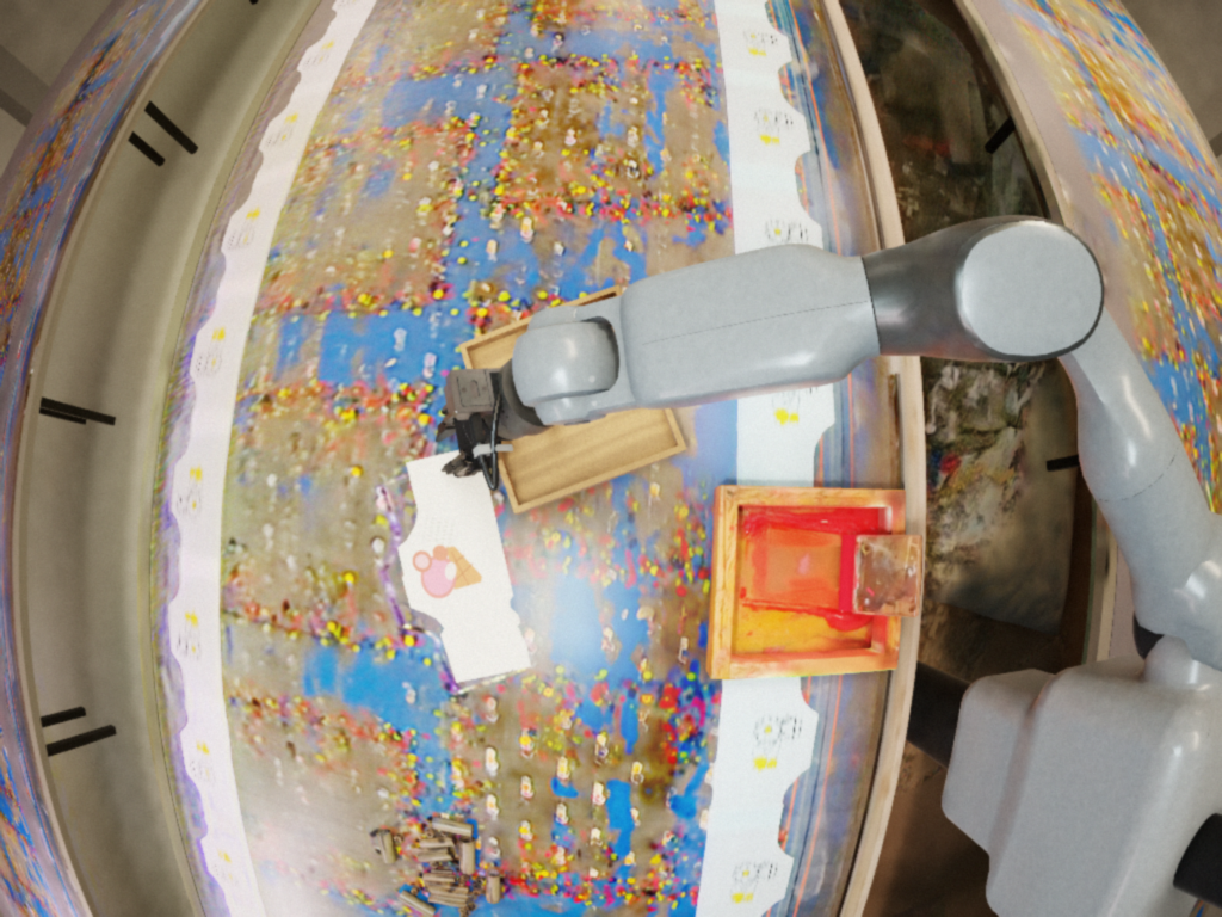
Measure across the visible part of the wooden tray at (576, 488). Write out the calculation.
Physical span: about 23.0 cm
Endpoints: (513, 512), (686, 447)
Span in pixels = sqrt((686 - 513)^2 + (512 - 447)^2) = 185 px
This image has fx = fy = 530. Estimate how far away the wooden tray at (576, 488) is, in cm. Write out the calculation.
Distance from the camera = focal length * physical span / span in pixels = 530 * 23.0 / 185 = 65.9 cm
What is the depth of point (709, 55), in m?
0.775
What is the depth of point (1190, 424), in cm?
66.0
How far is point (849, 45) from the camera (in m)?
0.782
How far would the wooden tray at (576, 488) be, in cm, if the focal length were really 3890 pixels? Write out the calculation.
Distance from the camera = focal length * physical span / span in pixels = 3890 * 23.0 / 185 = 483.6 cm
